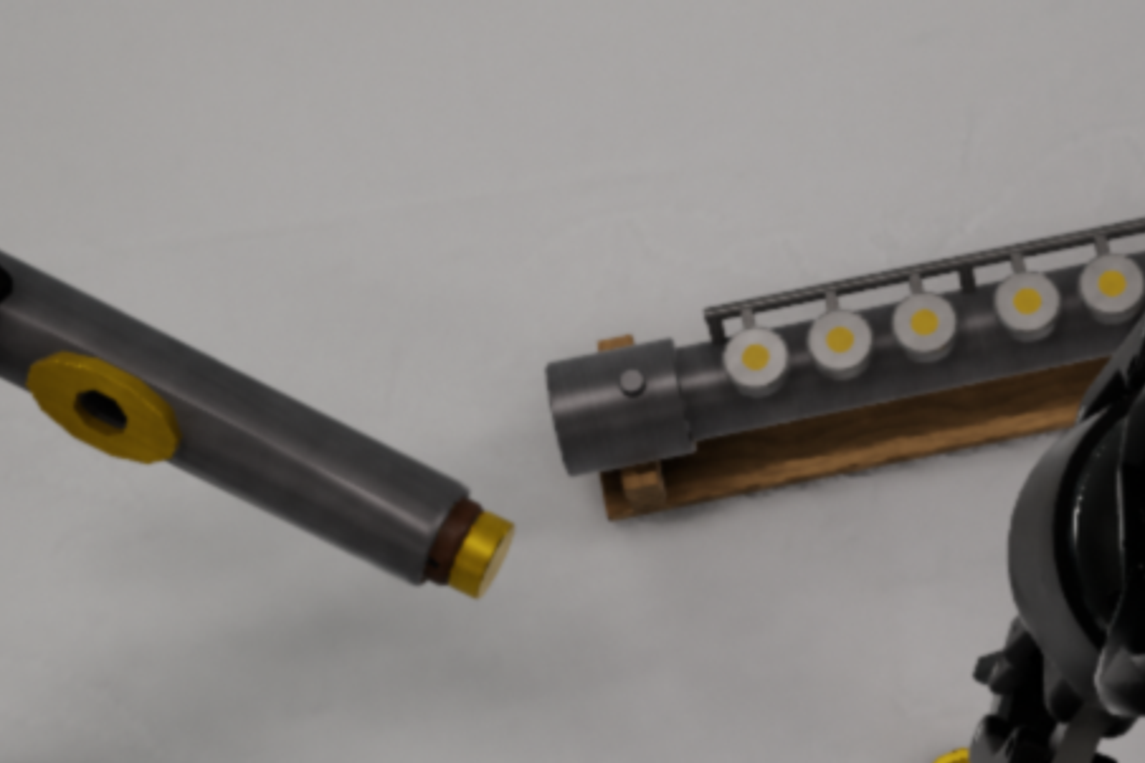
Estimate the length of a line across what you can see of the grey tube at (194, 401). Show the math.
Real span: about 3.2 cm
Opposite edges: (164, 461), (215, 360)
Apparent span = sqrt((215 - 164)^2 + (461 - 360)^2) = 113 px
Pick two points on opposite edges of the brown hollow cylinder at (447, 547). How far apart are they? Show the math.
Real span: about 2.5 cm
Opposite edges: (431, 582), (471, 499)
Apparent span = sqrt((471 - 431)^2 + (582 - 499)^2) = 92 px
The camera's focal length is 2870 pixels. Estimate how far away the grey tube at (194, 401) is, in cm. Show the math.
Depth = focal length * real span / apparent span = 2870 * 3.2 / 113 = 81.3 cm
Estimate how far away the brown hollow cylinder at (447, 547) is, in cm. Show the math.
Depth = focal length * real span / apparent span = 2870 * 2.5 / 92 = 78.0 cm
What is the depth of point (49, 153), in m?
1.041
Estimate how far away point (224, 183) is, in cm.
103.2
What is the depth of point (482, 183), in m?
1.023
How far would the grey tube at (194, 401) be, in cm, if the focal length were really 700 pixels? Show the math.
Depth = focal length * real span / apparent span = 700 * 3.2 / 113 = 19.8 cm
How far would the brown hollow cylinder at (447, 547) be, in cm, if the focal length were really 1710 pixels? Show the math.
Depth = focal length * real span / apparent span = 1710 * 2.5 / 92 = 46.5 cm
